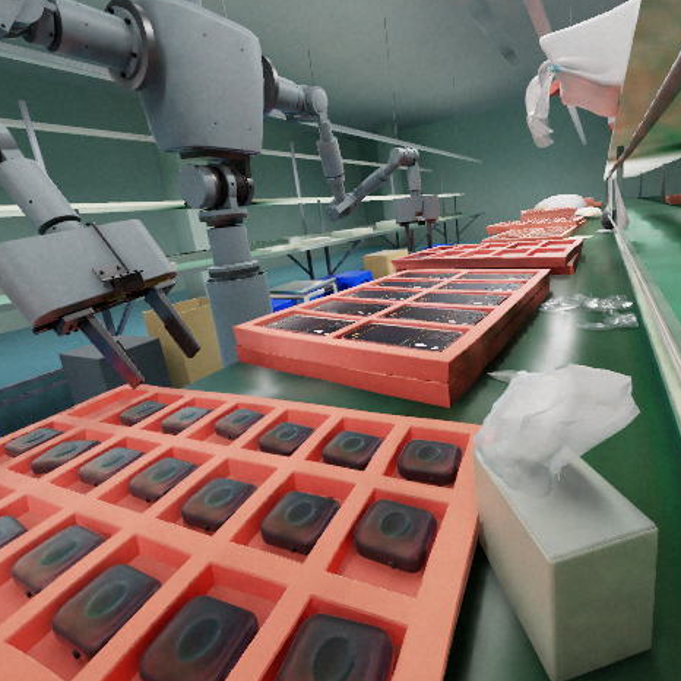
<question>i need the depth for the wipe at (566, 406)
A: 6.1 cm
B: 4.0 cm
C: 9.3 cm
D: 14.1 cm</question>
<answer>D</answer>
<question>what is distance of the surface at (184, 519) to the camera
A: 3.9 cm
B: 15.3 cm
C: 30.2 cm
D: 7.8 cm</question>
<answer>C</answer>
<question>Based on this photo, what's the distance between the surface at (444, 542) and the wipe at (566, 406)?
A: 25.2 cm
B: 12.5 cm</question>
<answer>B</answer>
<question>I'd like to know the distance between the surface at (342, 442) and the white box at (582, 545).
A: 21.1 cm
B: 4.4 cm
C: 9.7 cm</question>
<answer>A</answer>
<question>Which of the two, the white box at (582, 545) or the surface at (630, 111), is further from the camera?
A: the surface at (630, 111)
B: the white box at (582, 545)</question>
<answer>A</answer>
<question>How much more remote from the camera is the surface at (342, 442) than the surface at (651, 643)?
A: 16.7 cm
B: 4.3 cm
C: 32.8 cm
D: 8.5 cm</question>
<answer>A</answer>
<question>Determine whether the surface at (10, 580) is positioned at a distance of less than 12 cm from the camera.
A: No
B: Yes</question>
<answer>A</answer>
